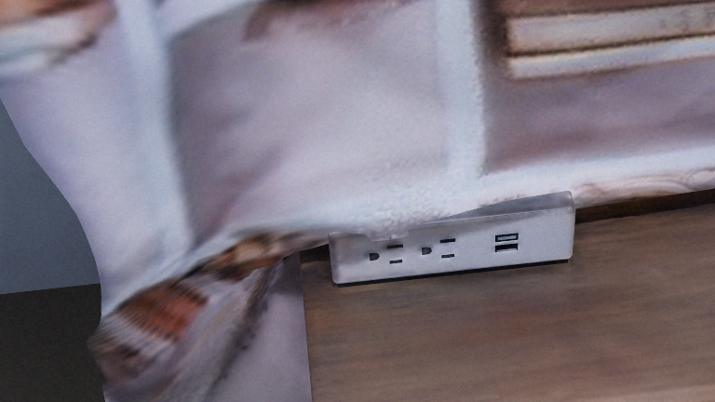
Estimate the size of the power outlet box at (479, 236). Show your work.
Real size ≈ 13.8 cm
Edge pixels: (329, 253), (574, 226)
Apparent size = √((574 - 329)² + (253 - 226)²) = 246 px
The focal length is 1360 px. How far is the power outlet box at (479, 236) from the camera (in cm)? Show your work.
Depth = focal length · real size / apparent size = 1360 · 13.8 / 246 = 76.3 cm
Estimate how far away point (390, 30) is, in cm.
68.7
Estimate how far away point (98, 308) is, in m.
1.925
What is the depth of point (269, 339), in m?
0.863
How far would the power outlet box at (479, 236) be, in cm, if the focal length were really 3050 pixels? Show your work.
Depth = focal length · real size / apparent size = 3050 · 13.8 / 246 = 171.1 cm
